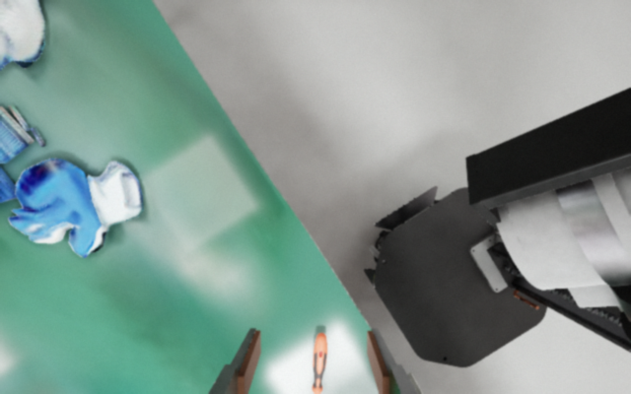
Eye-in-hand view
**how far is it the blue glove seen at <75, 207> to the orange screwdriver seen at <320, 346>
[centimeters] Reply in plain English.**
The estimated distance from the orange screwdriver seen at <320, 346> to the blue glove seen at <75, 207> is 46.1 cm.

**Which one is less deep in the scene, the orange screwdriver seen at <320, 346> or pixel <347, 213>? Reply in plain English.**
From the camera's viewpoint, the closer of the orange screwdriver seen at <320, 346> and pixel <347, 213> is the orange screwdriver seen at <320, 346>.

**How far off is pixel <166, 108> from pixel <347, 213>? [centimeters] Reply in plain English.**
Measured point to point, pixel <347, 213> and pixel <166, 108> are 89.4 cm apart.

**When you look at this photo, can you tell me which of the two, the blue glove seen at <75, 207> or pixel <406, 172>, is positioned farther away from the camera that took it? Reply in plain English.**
In this photo, of the blue glove seen at <75, 207> and pixel <406, 172>, the more distant one is pixel <406, 172>.

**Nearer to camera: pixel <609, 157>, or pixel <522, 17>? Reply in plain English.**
Measured from the camera, the closer of pixel <609, 157> and pixel <522, 17> is pixel <609, 157>.

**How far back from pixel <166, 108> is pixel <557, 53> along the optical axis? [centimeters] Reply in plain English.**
The additional distance from the camera to pixel <557, 53>, beyond pixel <166, 108>, is 76.4 cm.

